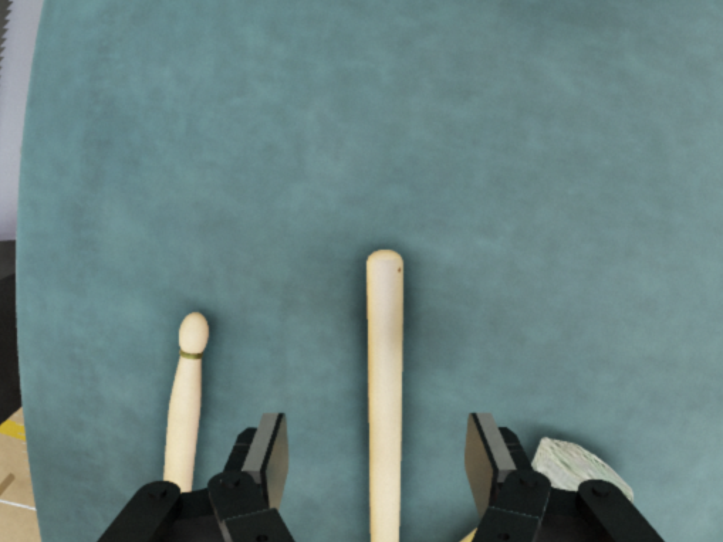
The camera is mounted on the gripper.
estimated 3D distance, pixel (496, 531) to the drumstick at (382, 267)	140 mm
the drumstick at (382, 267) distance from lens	230 mm
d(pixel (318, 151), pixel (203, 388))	127 mm
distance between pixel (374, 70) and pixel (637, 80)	120 mm
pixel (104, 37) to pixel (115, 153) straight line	57 mm
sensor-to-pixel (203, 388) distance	261 mm
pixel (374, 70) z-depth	228 mm
